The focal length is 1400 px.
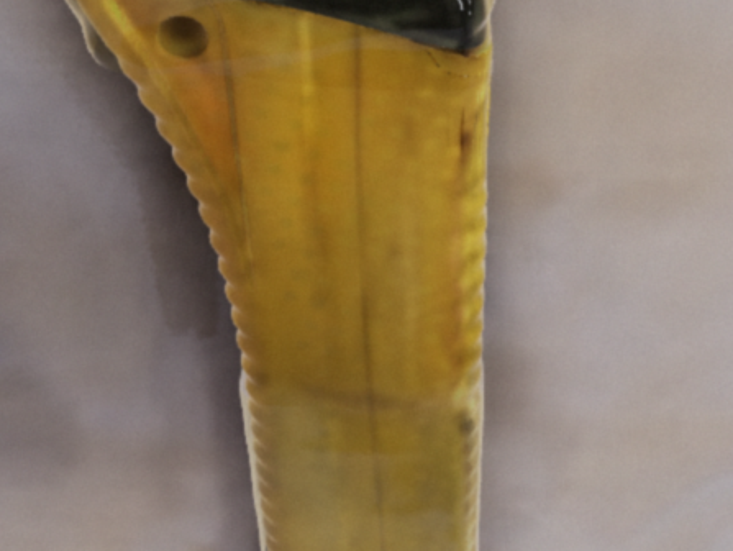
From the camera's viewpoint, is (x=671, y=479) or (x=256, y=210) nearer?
(x=256, y=210)

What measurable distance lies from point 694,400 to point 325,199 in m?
0.06

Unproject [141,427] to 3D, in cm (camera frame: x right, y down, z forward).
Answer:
(-2.4, 1.6, 15.3)

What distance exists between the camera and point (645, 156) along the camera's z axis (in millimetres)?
131

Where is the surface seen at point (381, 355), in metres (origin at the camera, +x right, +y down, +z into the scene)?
(0.001, 0.007, 0.130)

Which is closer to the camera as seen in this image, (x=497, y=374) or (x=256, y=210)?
(x=256, y=210)

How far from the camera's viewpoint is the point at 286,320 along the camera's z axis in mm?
127

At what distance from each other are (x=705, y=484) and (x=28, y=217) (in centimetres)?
8.5

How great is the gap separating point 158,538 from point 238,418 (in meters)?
0.02

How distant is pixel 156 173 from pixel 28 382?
0.03 metres

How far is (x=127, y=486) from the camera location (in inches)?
6.31

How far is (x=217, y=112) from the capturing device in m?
0.11

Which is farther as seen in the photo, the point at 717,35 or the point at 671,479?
the point at 671,479

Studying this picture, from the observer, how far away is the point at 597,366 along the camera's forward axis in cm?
15.1

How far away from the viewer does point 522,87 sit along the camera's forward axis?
0.12m

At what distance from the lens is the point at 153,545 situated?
168 millimetres

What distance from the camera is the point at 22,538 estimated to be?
0.544ft

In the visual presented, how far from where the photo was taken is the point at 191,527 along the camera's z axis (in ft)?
0.55

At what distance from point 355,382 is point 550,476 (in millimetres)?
40

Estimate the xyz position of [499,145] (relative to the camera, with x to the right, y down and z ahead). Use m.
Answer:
(0.012, -0.012, 0.129)
